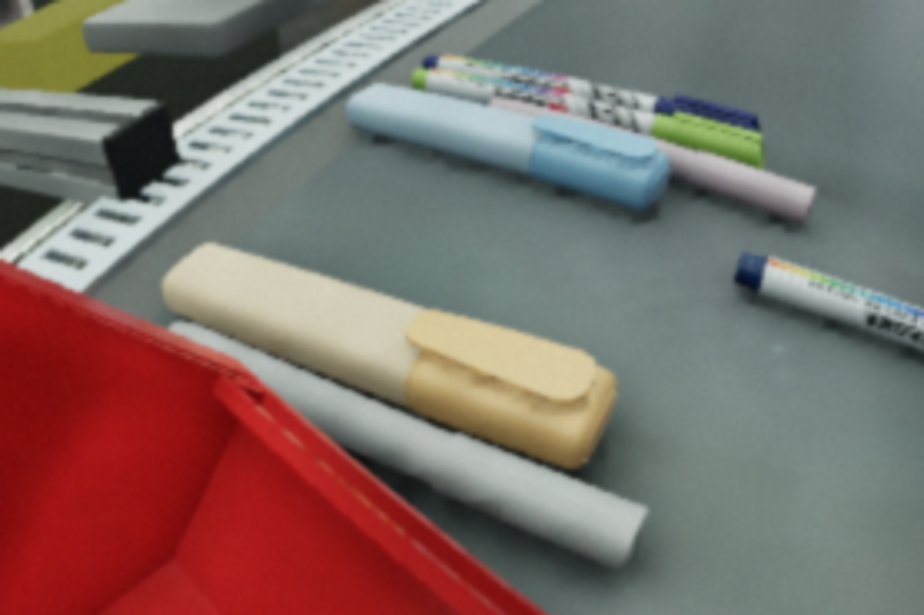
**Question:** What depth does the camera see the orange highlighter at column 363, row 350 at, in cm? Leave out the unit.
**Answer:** 16.1

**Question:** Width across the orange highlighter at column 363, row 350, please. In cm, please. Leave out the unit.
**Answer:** 2.2

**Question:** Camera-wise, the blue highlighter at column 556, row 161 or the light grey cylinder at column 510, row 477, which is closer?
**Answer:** light grey cylinder

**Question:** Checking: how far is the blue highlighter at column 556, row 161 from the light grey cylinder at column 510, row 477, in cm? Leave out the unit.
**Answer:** 12.4

